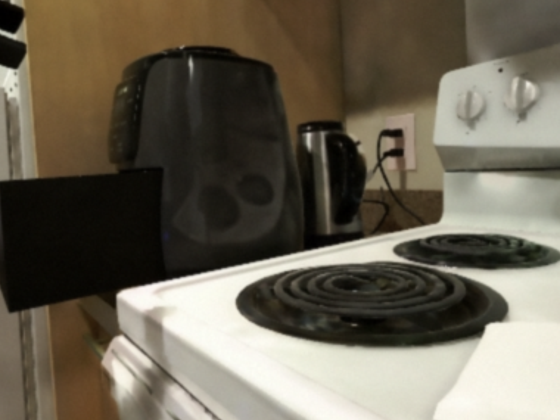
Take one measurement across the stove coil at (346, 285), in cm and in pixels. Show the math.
True size ≈ 16.3 cm
Opposite edges: (284, 276), (456, 302)
Apparent size = √((456 - 284)² + (302 - 276)²) = 174 px
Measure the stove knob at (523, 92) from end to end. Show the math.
True size ≈ 4.8 cm
Opposite edges: (512, 111), (531, 81)
Apparent size = √((531 - 512)² + (111 - 81)²) = 36 px
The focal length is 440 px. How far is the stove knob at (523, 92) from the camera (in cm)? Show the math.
Distance = focal length × true size / apparent size = 440 × 4.8 / 36 = 58.7 cm
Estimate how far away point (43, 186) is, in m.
0.483
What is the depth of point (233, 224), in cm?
56.7
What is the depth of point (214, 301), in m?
0.411
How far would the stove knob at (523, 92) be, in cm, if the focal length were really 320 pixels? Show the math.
Distance = focal length × true size / apparent size = 320 × 4.8 / 36 = 42.7 cm
